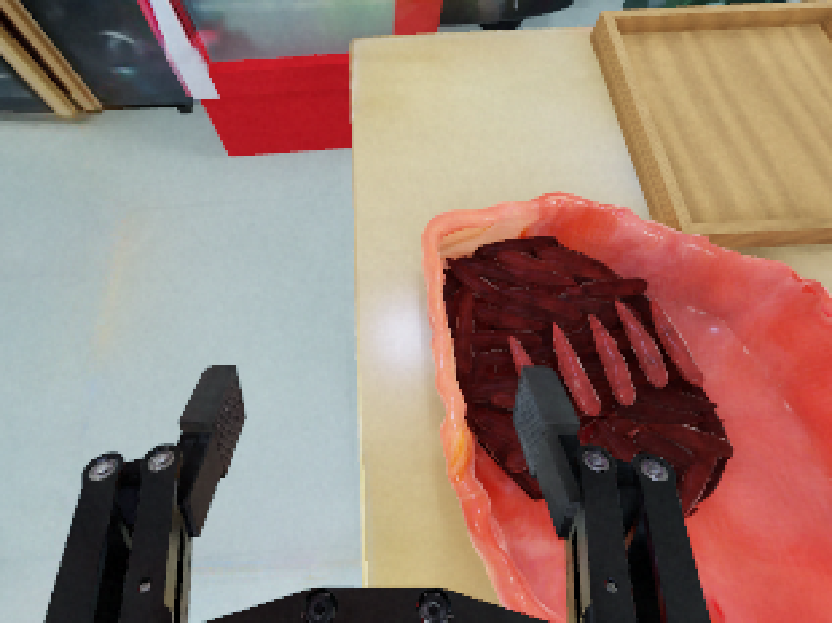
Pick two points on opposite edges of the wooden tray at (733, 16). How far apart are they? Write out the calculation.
Real span ≈ 18.0 cm
Edges: (614, 22), (831, 12)
Span in the image = √((831 − 614)² + (22 − 12)²) = 217 px
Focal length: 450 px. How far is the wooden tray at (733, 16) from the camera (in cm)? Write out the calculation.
Depth = focal length × real span ÷ span in the image = 450 × 18.0 ÷ 217 = 37.3 cm
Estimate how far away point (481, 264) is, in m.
0.280
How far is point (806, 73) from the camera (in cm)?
36.5
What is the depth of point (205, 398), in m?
0.103
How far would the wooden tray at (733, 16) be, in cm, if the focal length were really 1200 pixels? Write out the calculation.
Depth = focal length × real span ÷ span in the image = 1200 × 18.0 ÷ 217 = 99.5 cm
